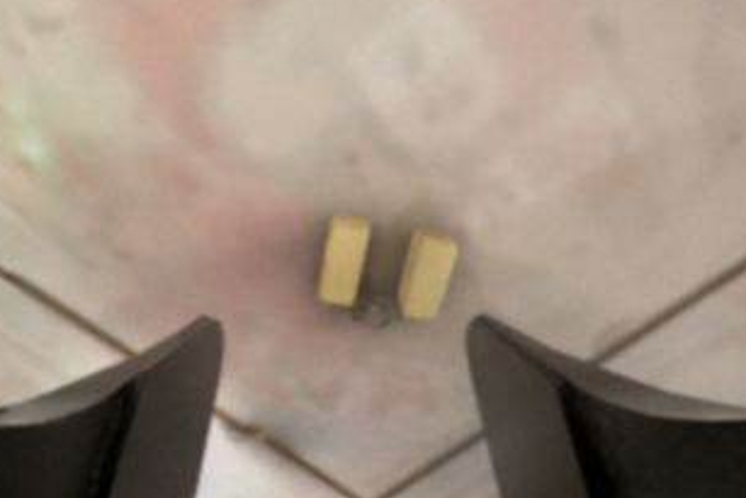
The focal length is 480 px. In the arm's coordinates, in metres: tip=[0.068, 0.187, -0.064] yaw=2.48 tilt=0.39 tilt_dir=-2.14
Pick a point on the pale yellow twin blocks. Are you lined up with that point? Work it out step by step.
Pale yellow twin blocks: at (334, 287)
Where the gripper would land: (343, 271)
Offset right in the picture ≈ -0.003 m
Offset up in the picture ≈ -0.007 m
Picture right, in the arm's axes = (cos(yaw), sin(yaw)) = (cos(2.48), sin(2.48)) = (-0.789, 0.614)
Picture up, in the arm's axes = (-sin(yaw), cos(yaw)) = (-0.614, -0.789)
Move = offset right * picture right + offset up * picture up = -0.003 * (-0.789, 0.614) + (-0.007) * (-0.614, -0.789) = (0.007, 0.004) m
Target = tip + move = (0.068, 0.187) + (0.007, 0.004) = (0.075, 0.191) m
Distance to move = sqrt(0.007^2 + 0.004^2) = 0.008 m
Lined up (within 0.02 m)? 0.008 < 0.02, so yes
